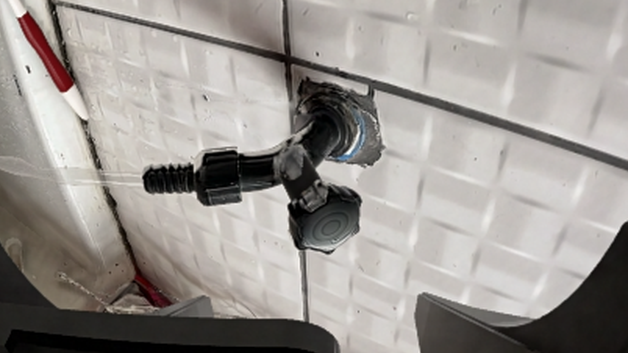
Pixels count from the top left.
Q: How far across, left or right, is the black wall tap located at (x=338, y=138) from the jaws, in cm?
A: right 1.3cm
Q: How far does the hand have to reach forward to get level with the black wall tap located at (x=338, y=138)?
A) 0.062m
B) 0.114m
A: B
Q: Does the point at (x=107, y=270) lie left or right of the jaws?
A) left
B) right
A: A
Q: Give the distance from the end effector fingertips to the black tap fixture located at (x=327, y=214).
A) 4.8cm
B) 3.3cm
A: A
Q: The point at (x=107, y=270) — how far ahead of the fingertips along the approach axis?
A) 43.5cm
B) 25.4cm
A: B
